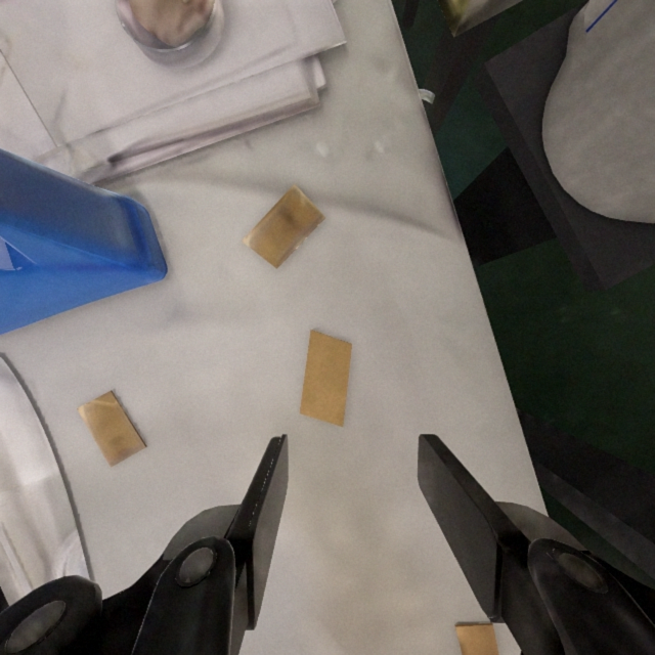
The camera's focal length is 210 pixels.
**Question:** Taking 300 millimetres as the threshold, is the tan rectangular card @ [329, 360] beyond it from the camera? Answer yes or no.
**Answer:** no

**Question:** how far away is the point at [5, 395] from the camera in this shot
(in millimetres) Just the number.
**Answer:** 191

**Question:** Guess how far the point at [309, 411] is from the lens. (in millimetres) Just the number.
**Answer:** 184

